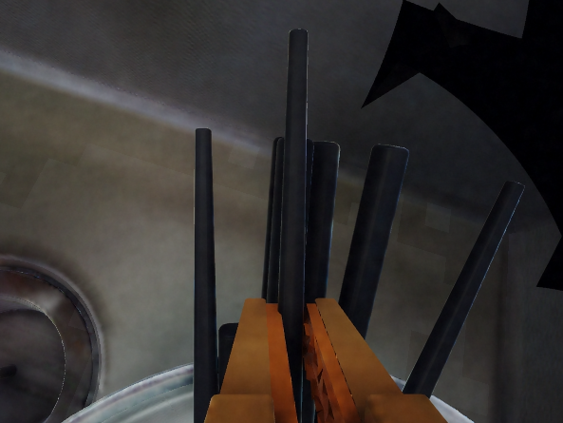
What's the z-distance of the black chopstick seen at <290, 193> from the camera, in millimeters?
67 millimeters.
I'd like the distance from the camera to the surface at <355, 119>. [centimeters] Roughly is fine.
19 centimeters.
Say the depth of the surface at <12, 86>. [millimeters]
201 millimeters.
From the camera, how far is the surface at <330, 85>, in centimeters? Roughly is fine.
17 centimeters.
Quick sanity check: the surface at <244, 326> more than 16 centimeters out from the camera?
No.
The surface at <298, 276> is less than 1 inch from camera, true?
No.
